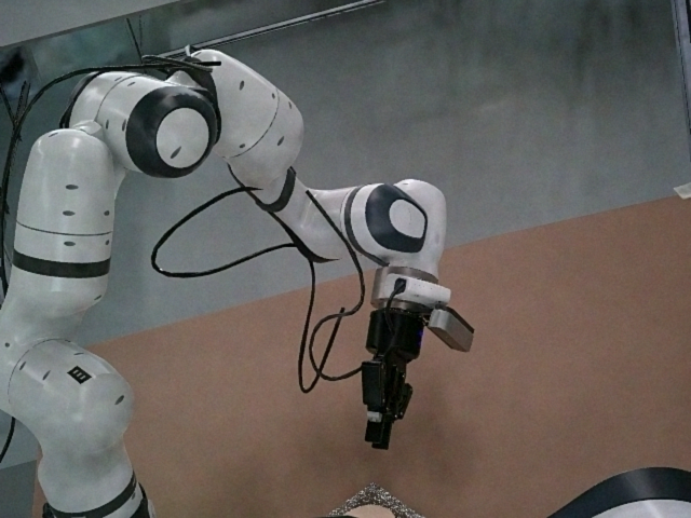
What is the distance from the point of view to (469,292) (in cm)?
232.3

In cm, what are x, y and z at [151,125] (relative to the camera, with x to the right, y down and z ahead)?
(-21.4, -14.7, 159.2)

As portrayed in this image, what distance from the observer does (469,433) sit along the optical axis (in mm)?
2020

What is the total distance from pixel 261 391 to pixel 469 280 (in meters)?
0.396

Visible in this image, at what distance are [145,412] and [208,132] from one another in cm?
73.4

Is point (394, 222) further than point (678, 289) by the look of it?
No

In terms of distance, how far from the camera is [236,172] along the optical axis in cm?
182.6

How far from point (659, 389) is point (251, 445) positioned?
592 mm

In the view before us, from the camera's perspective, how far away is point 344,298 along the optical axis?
2.393 m

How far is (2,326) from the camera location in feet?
5.496

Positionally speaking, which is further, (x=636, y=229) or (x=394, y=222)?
(x=636, y=229)

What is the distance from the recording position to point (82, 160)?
1.610 metres

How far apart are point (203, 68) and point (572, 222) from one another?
962mm

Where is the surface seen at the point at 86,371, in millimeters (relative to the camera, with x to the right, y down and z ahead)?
(-291, 127, 1619)

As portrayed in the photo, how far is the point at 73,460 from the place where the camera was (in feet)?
5.470

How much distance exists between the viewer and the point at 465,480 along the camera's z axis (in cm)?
193.6

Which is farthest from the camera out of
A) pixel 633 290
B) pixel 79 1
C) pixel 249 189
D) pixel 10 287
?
pixel 633 290

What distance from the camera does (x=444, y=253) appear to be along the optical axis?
8.019 feet

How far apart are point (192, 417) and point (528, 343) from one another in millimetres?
523

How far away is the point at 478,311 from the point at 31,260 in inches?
33.96

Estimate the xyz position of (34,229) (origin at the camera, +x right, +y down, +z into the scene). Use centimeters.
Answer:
(-35.1, -3.3, 162.2)

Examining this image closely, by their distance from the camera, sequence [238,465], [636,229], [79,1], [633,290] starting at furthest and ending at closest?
1. [636,229]
2. [633,290]
3. [238,465]
4. [79,1]

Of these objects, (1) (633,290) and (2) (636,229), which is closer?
(1) (633,290)
